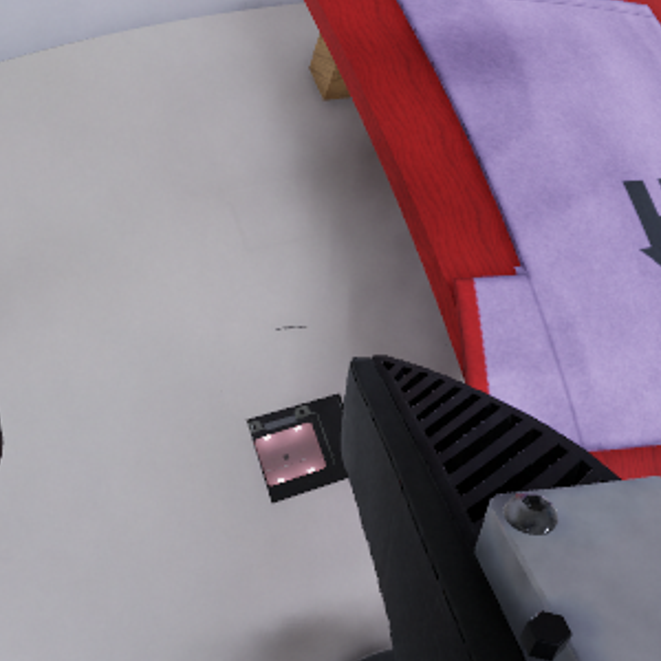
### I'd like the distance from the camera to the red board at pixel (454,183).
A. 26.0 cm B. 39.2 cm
B

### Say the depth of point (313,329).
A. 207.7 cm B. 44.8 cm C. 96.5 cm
B

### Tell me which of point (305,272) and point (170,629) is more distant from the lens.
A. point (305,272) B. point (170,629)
A

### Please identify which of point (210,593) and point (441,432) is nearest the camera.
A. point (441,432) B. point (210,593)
A

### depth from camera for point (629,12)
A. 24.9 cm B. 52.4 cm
B

